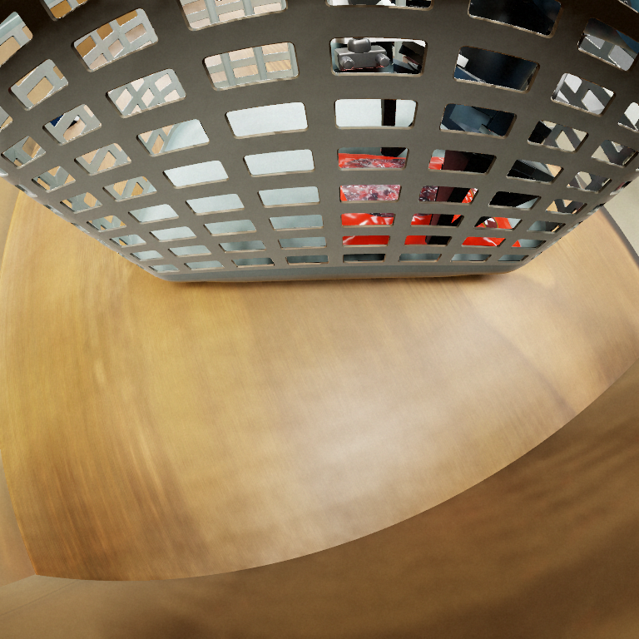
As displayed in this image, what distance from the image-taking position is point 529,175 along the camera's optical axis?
0.404 feet

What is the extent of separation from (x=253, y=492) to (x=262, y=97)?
0.769ft

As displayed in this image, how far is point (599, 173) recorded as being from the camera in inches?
3.60

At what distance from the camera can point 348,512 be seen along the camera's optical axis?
7.68 inches

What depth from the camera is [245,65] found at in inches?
9.94

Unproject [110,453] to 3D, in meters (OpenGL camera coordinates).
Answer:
(-0.186, -0.119, -0.220)

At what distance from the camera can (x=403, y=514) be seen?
19.1 centimetres

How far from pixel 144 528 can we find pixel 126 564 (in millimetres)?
51

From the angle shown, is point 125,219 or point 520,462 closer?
point 125,219

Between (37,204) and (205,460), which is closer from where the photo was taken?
(205,460)

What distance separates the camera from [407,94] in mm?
77

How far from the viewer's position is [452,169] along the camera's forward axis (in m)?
0.130

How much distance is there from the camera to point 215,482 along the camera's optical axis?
209 millimetres

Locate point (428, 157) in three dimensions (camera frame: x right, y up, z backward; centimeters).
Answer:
(4.2, 6.2, -10.5)

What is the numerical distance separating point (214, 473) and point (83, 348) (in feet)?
0.611

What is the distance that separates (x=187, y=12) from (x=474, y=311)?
125.1cm
